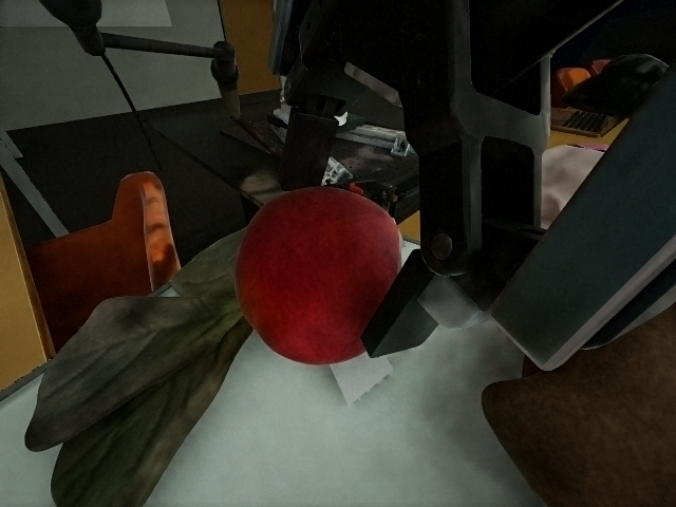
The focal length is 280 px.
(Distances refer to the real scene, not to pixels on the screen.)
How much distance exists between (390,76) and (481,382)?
0.440ft

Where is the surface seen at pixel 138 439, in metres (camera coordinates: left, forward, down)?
(0.067, 0.094, 0.062)

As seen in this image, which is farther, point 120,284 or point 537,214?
point 120,284

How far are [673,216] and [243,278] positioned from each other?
10.4cm

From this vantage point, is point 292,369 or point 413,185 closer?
point 292,369

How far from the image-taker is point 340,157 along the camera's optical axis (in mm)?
706

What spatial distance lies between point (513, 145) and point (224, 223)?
1.976m

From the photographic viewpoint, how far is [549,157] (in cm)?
49.5

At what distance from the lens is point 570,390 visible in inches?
2.96

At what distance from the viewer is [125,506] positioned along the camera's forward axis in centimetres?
8.3

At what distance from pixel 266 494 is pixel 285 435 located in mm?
19

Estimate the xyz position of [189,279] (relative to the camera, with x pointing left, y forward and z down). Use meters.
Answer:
(0.085, 0.162, 0.015)

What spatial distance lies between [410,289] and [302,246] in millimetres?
46

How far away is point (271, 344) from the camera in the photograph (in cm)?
11.0

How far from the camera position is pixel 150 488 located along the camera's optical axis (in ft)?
0.288

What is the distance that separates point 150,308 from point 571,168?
58.8 cm

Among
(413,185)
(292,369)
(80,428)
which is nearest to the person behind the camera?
(80,428)

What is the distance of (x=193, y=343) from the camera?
0.111 meters

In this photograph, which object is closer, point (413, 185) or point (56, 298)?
point (413, 185)

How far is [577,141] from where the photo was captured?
2.978ft

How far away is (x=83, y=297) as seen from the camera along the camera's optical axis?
2.362 ft

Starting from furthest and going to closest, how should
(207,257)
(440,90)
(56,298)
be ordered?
(56,298) > (207,257) > (440,90)

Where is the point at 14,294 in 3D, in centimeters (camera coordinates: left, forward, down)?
(43.6, 38.0, 5.5)
